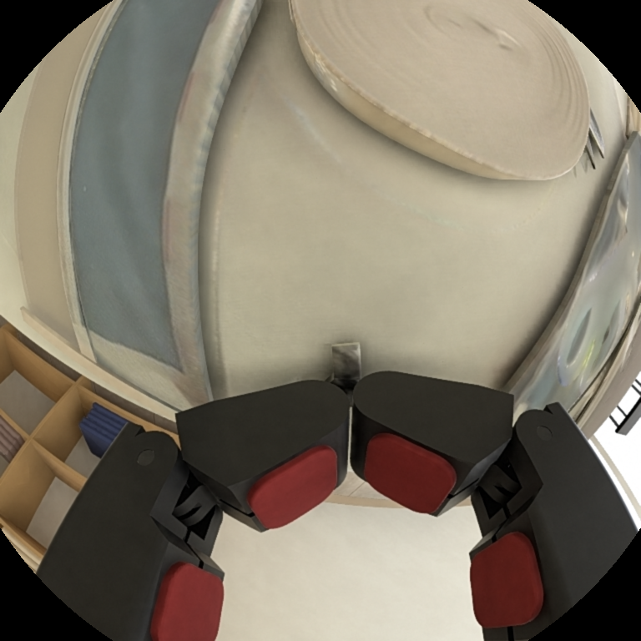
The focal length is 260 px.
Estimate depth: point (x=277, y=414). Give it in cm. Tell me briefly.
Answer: About 7.5 centimetres from the camera.
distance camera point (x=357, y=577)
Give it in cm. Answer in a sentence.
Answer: Its depth is about 102.8 centimetres.
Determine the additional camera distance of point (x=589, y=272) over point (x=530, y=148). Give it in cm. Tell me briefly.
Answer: About 2.9 centimetres further away.
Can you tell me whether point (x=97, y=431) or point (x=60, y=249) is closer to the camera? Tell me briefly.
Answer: Closer: point (x=60, y=249)
